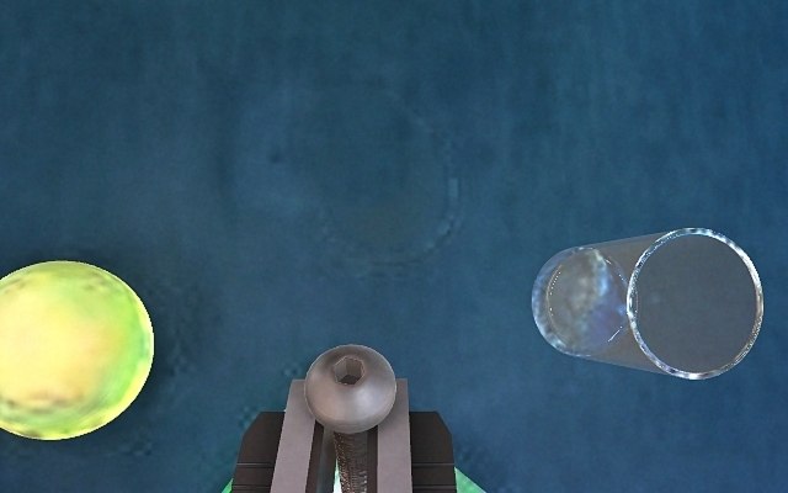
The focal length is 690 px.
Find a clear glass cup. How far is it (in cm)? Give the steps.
Pixel: (708, 308)
Opposite edges: (538, 273), (761, 316)
Span in pixels = √((761 - 538)² + (316 - 273)²) = 227 px
Actual span ≈ 10.0 cm
Distance from the camera = focal length × actual span / span in pixels = 690 × 10.0 / 227 = 30.4 cm
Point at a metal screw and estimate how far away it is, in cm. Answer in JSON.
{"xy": [342, 393], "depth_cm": 10.5}
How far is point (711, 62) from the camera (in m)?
0.365
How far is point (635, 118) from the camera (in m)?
0.355
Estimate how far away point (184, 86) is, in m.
0.313
